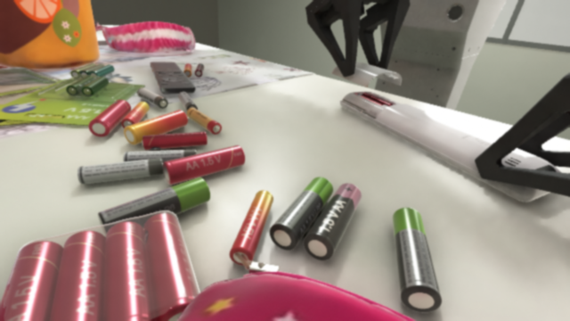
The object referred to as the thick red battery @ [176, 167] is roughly 4.9 centimetres long.
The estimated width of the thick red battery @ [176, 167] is 1.3 centimetres.
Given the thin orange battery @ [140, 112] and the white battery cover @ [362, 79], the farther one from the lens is the white battery cover.
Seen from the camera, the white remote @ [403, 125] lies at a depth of 24.8 centimetres.
